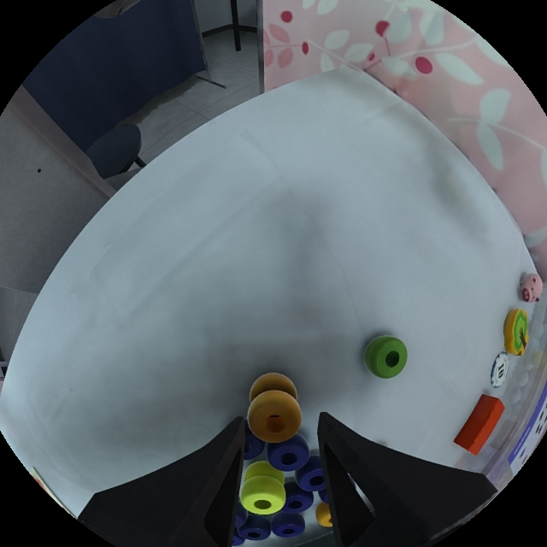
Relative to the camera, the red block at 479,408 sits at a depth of 11.1 centimetres.
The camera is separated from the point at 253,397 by 11.0 centimetres.
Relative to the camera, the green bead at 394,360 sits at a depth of 11.8 centimetres.
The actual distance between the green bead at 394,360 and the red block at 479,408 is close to 14.1 centimetres.
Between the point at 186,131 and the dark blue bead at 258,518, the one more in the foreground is the dark blue bead at 258,518.
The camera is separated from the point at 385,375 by 11.2 centimetres.
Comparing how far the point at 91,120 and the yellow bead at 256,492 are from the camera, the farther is the point at 91,120.
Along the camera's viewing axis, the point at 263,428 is 8.9 centimetres out.
